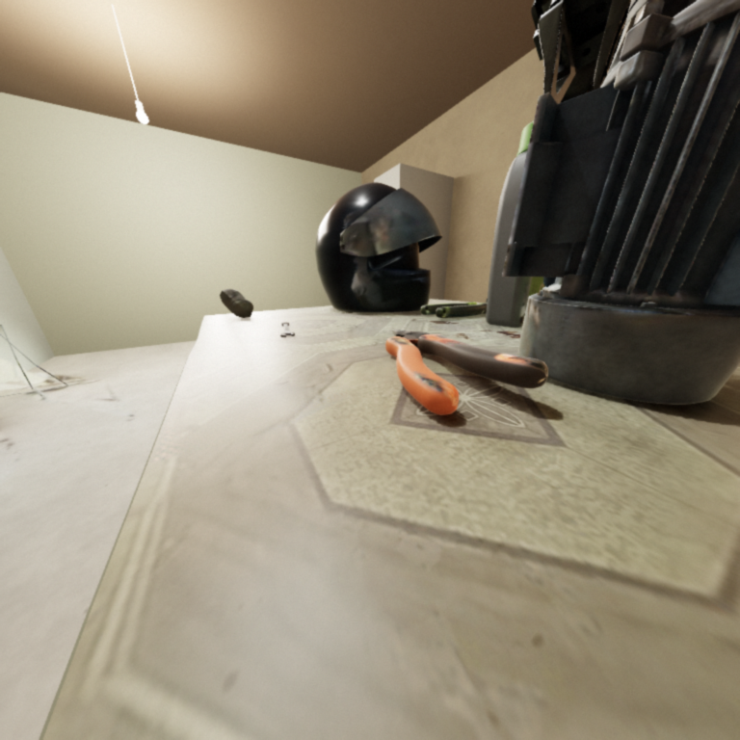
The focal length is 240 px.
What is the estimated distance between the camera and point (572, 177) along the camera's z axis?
0.15 meters

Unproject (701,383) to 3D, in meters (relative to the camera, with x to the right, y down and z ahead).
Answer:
(0.187, 0.008, 0.137)

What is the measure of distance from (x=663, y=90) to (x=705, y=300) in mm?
104

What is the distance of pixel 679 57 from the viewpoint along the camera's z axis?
0.372 feet

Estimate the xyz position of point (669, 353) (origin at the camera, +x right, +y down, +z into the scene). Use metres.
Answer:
(0.164, -0.009, 0.133)

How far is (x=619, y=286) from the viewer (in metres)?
0.14

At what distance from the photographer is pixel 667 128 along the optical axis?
4.55 inches

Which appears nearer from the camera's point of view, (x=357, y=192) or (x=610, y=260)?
(x=610, y=260)

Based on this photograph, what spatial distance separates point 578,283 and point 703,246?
0.05 meters

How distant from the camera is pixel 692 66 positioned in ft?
0.35

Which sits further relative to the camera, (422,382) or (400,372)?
(400,372)

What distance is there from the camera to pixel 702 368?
0.436 feet

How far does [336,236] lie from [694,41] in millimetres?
475

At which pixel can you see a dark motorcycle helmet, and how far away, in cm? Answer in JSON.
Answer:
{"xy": [393, 230], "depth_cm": 48.1}

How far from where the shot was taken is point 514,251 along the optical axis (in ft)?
0.56

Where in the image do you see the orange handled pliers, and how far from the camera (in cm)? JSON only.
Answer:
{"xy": [493, 362], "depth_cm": 15.0}

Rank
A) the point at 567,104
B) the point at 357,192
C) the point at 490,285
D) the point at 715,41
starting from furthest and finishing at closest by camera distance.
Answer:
the point at 357,192, the point at 490,285, the point at 567,104, the point at 715,41

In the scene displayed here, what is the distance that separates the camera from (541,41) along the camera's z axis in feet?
0.73

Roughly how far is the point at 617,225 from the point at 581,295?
0.04 meters
